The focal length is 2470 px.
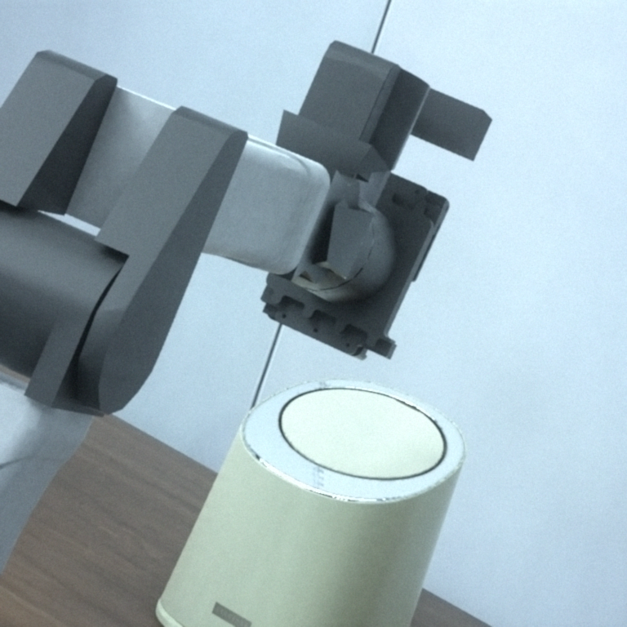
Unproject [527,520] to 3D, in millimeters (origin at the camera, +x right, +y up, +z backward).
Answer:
(150, -145, -1729)

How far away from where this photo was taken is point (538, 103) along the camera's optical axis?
1.713 meters

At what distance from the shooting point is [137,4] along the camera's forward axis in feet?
6.190

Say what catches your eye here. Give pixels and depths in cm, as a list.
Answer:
- cream colored bin (370, 572): 144.7 cm

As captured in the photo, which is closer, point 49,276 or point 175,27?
point 49,276

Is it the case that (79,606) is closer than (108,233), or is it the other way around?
(108,233)

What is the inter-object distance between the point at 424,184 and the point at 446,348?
118 millimetres

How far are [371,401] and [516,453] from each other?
22.7 centimetres

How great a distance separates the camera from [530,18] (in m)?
1.714

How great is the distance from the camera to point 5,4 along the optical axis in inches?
76.79

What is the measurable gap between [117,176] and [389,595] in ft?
1.746

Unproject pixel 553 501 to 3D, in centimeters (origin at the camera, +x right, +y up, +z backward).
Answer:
(16.7, -13.1, -171.7)

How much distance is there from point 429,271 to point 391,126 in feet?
1.696

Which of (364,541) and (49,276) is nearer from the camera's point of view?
(49,276)

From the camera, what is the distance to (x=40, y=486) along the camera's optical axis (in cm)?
98.0

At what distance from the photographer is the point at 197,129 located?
96.7cm

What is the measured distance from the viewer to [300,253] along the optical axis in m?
1.162

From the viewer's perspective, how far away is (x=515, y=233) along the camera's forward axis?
67.98 inches
